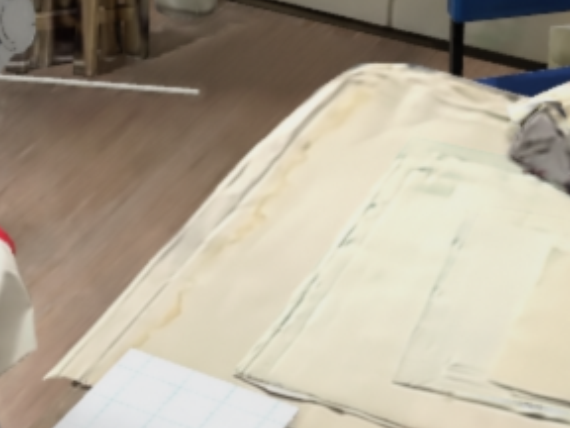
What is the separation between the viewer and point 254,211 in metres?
2.132

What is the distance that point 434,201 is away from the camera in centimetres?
214.9

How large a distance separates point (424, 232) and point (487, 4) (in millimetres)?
862

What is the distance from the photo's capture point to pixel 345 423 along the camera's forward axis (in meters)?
1.833

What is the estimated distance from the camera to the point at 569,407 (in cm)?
185.3

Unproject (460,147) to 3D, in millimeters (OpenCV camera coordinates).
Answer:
(217, -82, 2244)

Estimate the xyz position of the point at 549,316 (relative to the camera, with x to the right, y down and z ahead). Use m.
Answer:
(0.288, 0.111, 1.974)

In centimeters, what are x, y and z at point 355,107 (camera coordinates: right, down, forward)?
(9.0, -13.6, 232.3)

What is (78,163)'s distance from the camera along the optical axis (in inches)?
137.39

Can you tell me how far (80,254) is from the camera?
10.648 ft

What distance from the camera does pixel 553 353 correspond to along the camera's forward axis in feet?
6.309

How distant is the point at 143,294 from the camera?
2.004 meters

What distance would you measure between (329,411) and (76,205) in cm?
160.2

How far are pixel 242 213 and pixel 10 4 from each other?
1.494 ft

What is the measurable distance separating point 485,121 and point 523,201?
0.180 meters

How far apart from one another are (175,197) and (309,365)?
152.9cm

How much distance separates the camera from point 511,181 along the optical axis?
7.170 feet
